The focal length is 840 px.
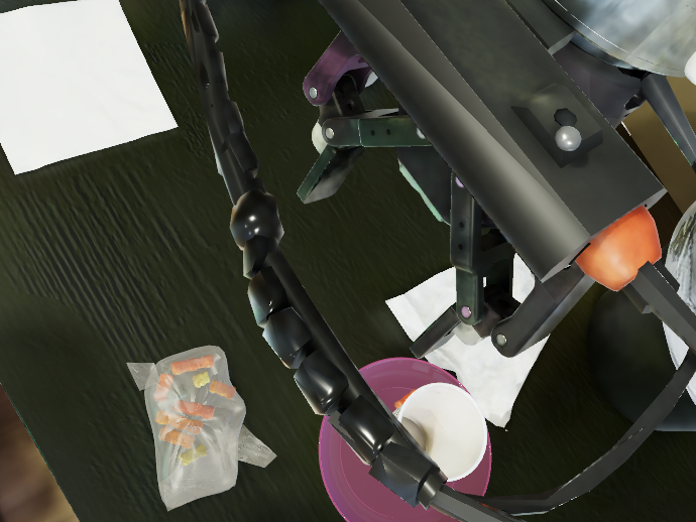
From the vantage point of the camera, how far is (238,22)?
3.141ft

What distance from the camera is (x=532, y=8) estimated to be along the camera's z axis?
24.4 cm

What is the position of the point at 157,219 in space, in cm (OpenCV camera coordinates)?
(-19.1, -4.2, 85.5)

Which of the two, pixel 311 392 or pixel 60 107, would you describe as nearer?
pixel 311 392

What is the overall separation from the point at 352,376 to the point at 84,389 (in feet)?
2.10

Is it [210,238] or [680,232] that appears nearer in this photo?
[680,232]

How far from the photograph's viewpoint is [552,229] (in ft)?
0.67

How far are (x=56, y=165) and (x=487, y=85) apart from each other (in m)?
0.71

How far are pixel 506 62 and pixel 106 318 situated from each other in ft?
2.16

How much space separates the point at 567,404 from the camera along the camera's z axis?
0.94 meters

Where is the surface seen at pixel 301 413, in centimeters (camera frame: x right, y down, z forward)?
(-4.6, 15.2, 83.9)

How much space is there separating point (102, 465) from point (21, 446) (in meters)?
0.71

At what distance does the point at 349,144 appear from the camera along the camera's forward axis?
366 millimetres

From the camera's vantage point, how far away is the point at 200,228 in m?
0.87

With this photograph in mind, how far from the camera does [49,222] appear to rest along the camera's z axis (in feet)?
2.69

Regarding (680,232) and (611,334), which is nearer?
(680,232)

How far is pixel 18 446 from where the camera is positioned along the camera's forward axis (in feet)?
4.58
